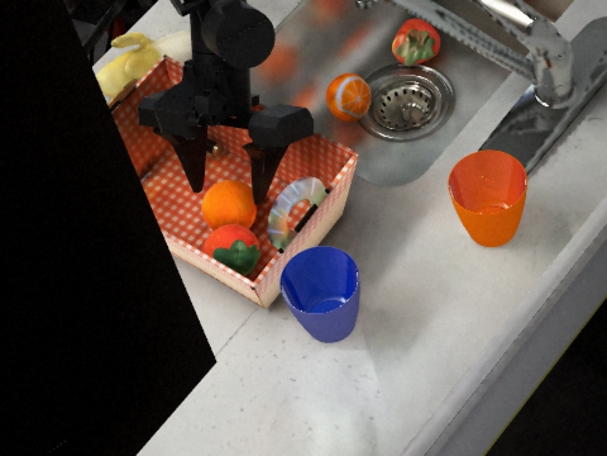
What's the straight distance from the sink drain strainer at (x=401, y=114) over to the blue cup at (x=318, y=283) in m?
0.43

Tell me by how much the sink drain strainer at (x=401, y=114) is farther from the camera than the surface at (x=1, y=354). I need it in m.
1.13

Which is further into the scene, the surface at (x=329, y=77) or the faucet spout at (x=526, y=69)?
surface at (x=329, y=77)

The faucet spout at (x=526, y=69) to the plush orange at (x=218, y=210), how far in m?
0.35

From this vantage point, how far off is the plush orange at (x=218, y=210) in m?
1.61

